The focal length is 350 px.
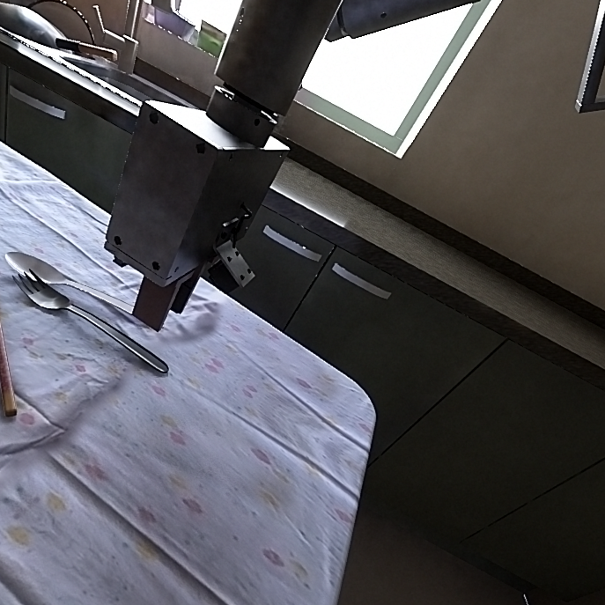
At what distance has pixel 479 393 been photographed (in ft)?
3.100

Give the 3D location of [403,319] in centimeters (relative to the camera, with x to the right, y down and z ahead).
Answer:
(22.6, 4.6, 88.8)

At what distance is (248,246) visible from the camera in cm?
85.5

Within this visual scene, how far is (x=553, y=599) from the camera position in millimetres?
1257

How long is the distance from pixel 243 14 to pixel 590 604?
1.713m

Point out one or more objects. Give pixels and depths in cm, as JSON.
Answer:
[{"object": "fork", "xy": [55, 300], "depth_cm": 31.9}]

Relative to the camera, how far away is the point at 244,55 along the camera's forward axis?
19.3 centimetres

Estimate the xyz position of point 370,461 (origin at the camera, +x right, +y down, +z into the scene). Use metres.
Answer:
(0.192, 0.486, 1.084)

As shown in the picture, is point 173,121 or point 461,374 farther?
point 461,374

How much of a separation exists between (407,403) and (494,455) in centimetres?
27.6

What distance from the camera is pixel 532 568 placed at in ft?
3.859

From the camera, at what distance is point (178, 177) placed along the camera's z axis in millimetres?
173

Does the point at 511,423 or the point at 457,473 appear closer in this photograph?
the point at 511,423

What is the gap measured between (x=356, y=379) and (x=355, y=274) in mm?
298

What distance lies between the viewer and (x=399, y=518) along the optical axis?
1272 millimetres

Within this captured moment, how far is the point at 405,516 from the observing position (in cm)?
126.4

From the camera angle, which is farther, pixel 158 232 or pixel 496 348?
pixel 496 348

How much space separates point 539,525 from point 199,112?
137.7cm
